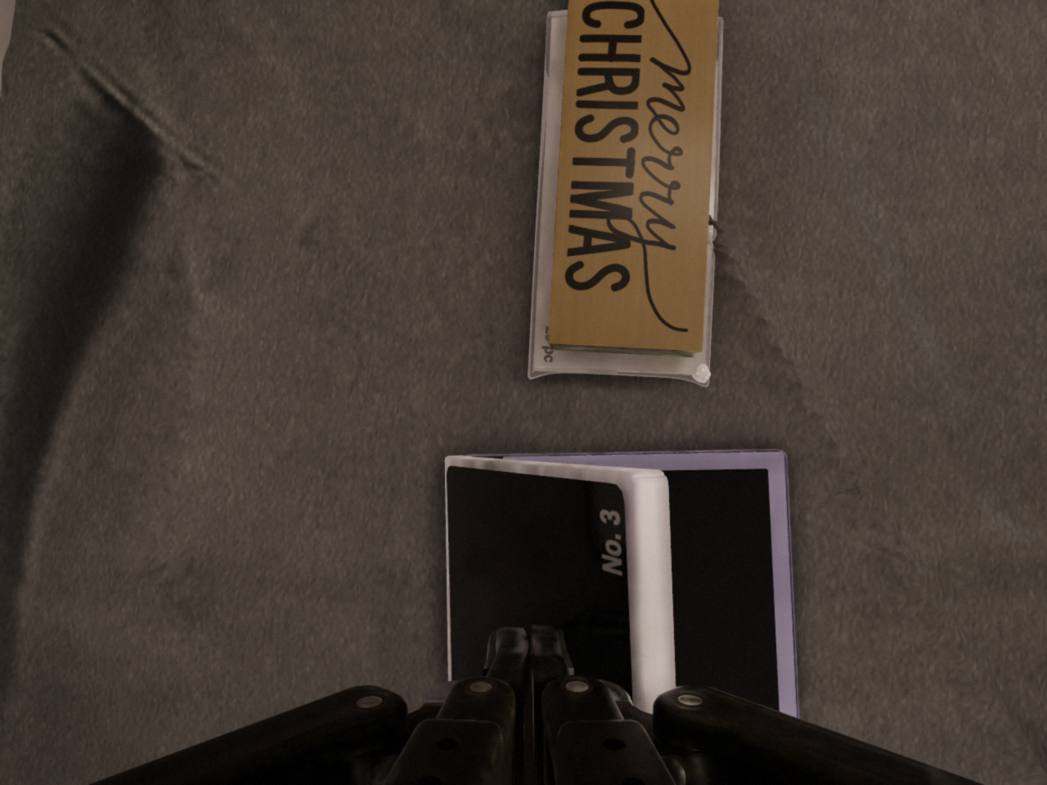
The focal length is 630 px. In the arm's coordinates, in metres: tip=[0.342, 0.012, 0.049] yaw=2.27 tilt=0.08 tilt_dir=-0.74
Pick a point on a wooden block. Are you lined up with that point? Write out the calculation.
Wooden block: pixel (636, 62)
Where the gripper would land: (532, 650)
Gap right in the image ≈ 0.034 m
Gap up in the image ≈ 0.183 m
Image right, in the arm's axes = (cos(yaw), sin(yaw)) = (cos(2.27), sin(2.27)) = (-0.644, 0.765)
Image up, in the arm's axes = (-sin(yaw), cos(yaw)) = (-0.765, -0.644)
Move = gap right × image right + gap up × image up = 0.034 × (-0.644, 0.765) + 0.183 × (-0.765, -0.644) = (-0.162, -0.092) m
Goal = tip + move = (0.342, 0.012) + (-0.162, -0.092) = (0.180, -0.080) m
Length of the move = √((-0.162)² + (-0.092)²) = 0.186 m
Lined up (within 0.02 m)? 0.186 ≥ 0.02, so no
